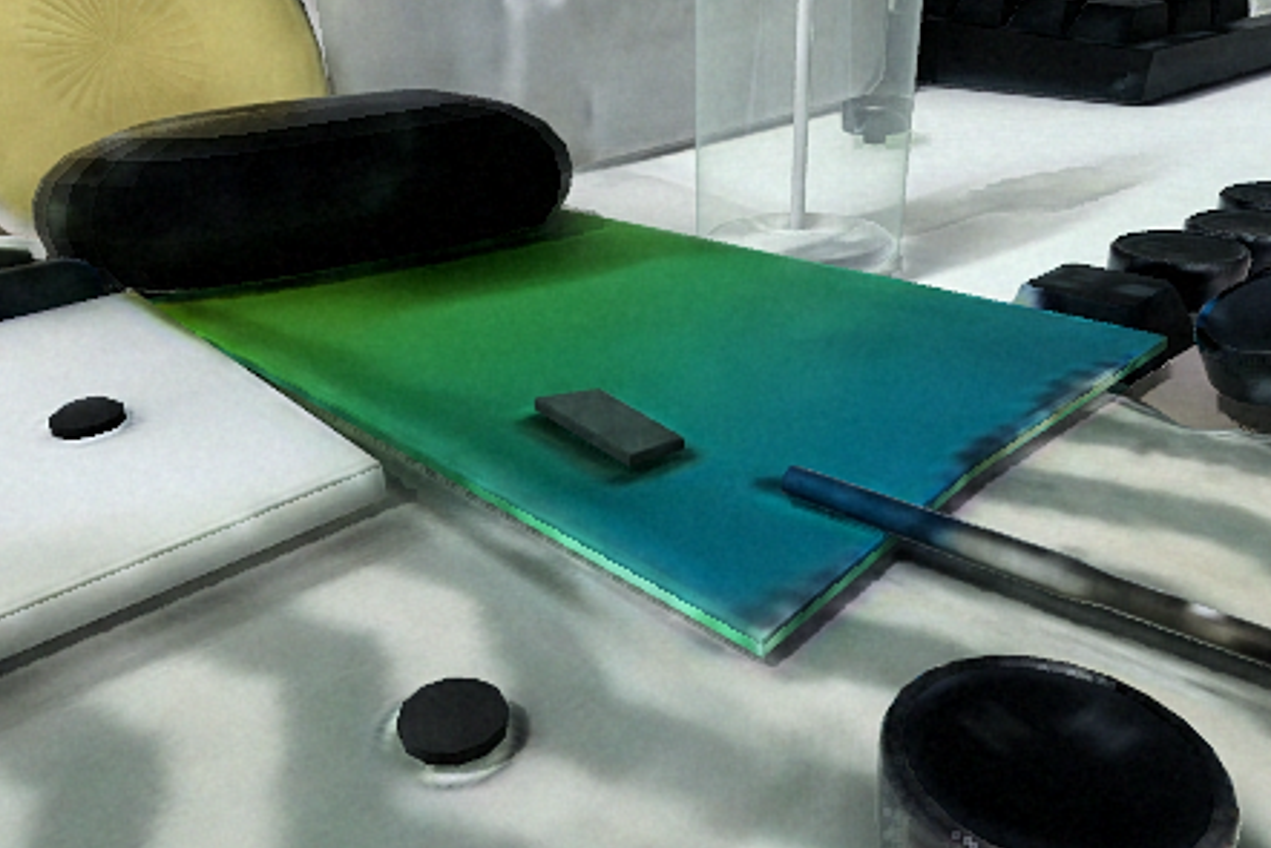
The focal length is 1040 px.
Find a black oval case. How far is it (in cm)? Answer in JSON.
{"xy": [237, 205], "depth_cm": 14.6}
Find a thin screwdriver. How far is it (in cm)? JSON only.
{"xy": [1048, 573], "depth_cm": 7.6}
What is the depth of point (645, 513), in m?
0.091
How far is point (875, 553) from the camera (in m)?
0.085
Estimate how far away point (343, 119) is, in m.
0.156
